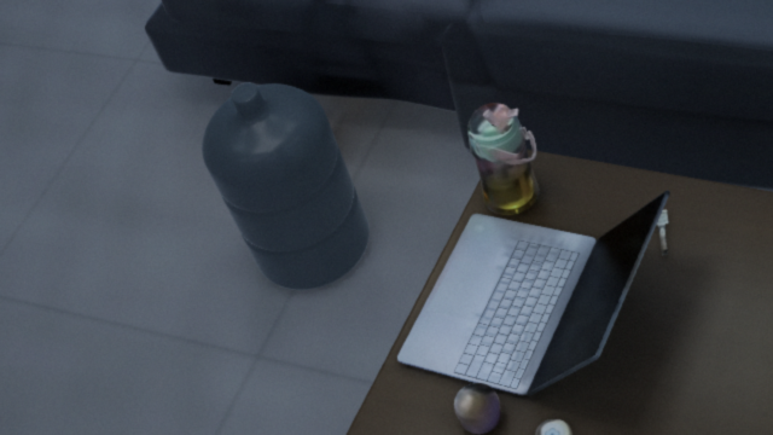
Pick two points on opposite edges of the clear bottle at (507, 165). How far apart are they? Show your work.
Physical size ≈ 9.2 cm
Endpoints: (477, 169), (530, 163)
Apparent size = √((530 - 477)² + (169 - 163)²) = 53 px
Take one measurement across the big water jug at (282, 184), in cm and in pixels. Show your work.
Physical size ≈ 26.3 cm
Endpoints: (229, 212), (341, 155)
Apparent size = √((341 - 229)² + (212 - 155)²) = 126 px
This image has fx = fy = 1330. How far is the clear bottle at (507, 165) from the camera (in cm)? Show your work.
Distance = focal length × physical size / apparent size = 1330 × 9.2 / 53 = 230.9 cm
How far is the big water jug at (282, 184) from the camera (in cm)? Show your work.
Distance = focal length × physical size / apparent size = 1330 × 26.3 / 126 = 277.6 cm
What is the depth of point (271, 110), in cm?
267.3
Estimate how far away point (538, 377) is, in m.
2.069
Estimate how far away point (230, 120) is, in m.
2.692
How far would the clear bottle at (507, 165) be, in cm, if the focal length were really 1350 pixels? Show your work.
Distance = focal length × physical size / apparent size = 1350 × 9.2 / 53 = 234.3 cm
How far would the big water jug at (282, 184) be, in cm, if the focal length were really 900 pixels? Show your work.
Distance = focal length × physical size / apparent size = 900 × 26.3 / 126 = 187.9 cm
